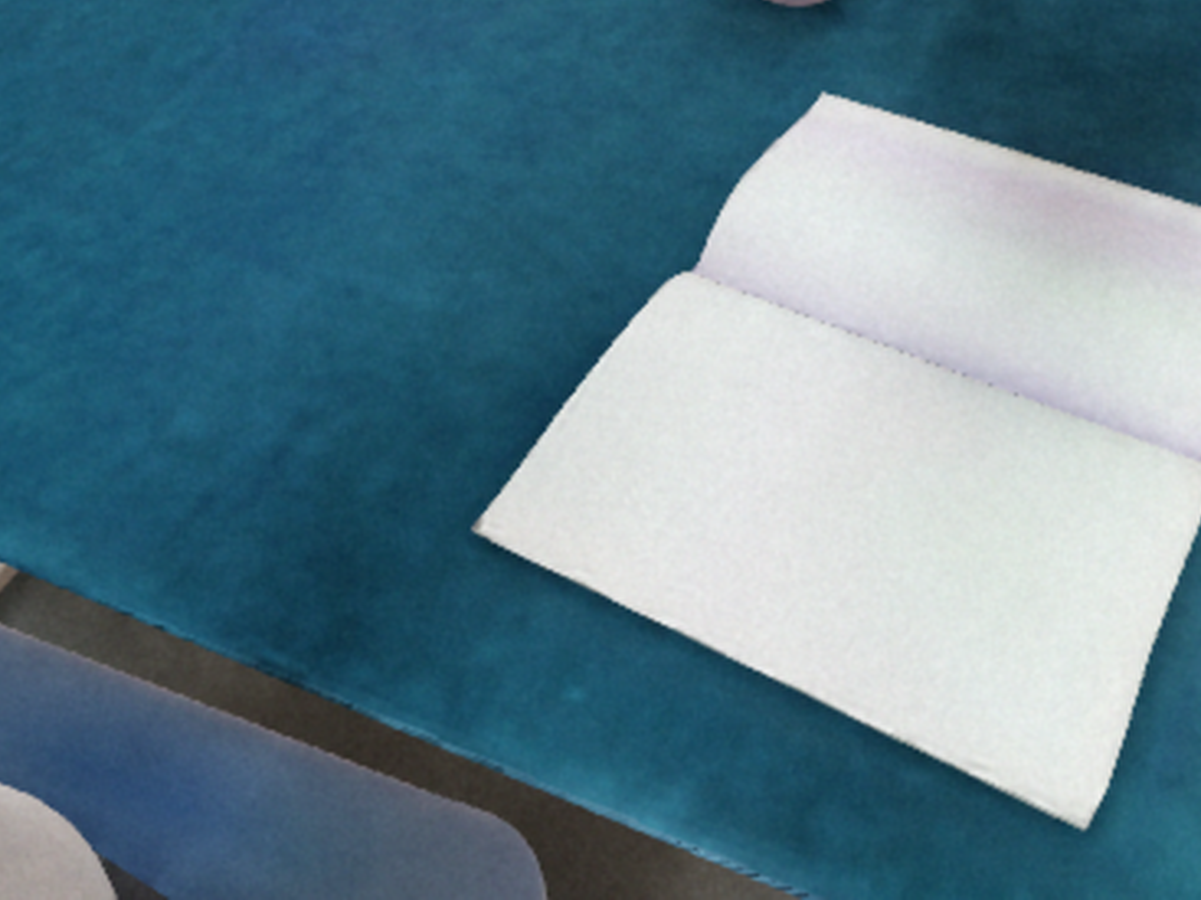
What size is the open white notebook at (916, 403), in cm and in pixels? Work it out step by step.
Physical size ~ 20.6 cm
Edge pixels: (668, 282), (1194, 539)
Size in the image = sqrt((1194 - 668)**2 + (539 - 282)**2) = 585 px
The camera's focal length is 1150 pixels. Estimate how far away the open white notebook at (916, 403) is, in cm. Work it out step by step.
Depth = focal length * physical size / size in the image = 1150 * 20.6 / 585 = 40.5 cm
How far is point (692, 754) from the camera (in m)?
0.332
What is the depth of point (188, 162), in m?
0.527
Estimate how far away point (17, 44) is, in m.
0.596
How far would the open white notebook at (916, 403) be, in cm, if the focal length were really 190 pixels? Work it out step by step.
Depth = focal length * physical size / size in the image = 190 * 20.6 / 585 = 6.7 cm
